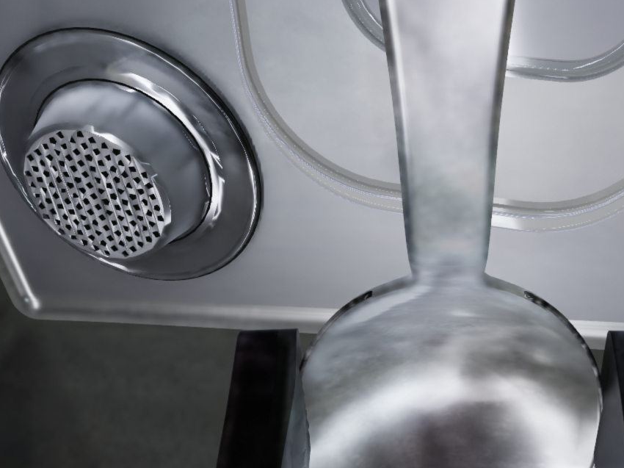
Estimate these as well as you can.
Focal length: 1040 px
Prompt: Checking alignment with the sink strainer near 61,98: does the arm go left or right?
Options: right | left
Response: left

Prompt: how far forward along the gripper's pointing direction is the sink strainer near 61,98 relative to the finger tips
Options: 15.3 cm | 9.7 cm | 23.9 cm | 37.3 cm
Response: 23.9 cm

